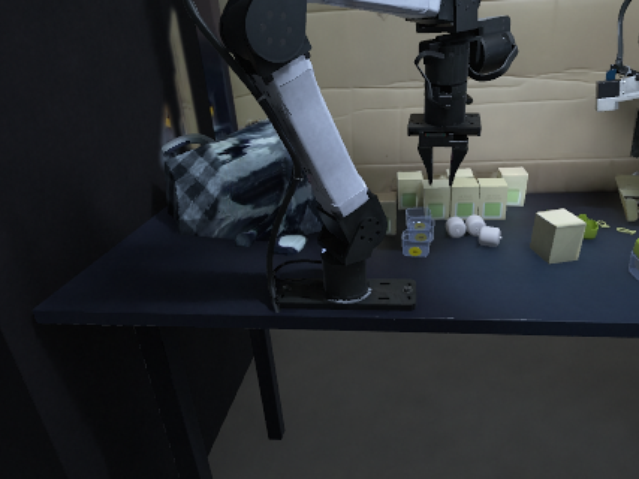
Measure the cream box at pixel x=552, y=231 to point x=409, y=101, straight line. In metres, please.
about 0.429 meters
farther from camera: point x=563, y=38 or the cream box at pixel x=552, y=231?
point x=563, y=38
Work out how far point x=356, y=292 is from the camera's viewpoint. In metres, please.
about 0.636 meters
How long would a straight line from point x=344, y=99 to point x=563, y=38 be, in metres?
about 0.438 meters
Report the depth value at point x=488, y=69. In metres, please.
about 0.622 meters
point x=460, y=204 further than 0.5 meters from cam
yep
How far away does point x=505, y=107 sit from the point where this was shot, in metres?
about 0.927 meters
